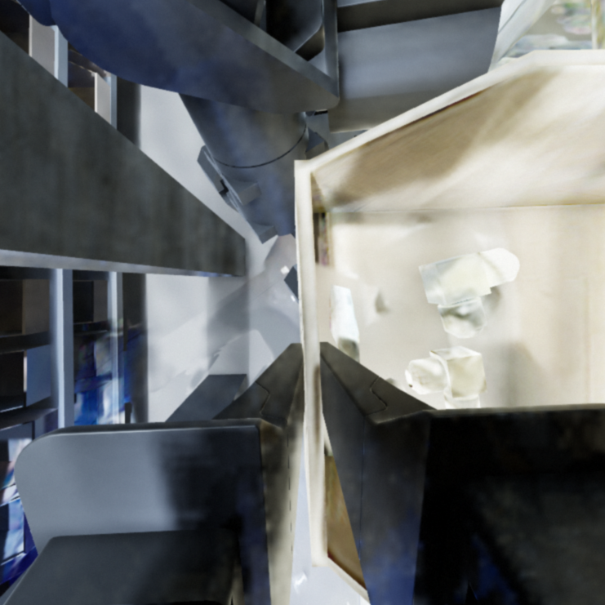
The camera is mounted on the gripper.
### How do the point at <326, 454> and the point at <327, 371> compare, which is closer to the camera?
The point at <327, 371>.

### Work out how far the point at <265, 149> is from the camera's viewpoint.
13.8 centimeters.

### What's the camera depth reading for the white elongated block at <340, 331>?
14.9 centimeters.

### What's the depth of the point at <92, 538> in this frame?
4.0 centimeters.

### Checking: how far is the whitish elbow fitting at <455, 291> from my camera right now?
13.5 centimeters.

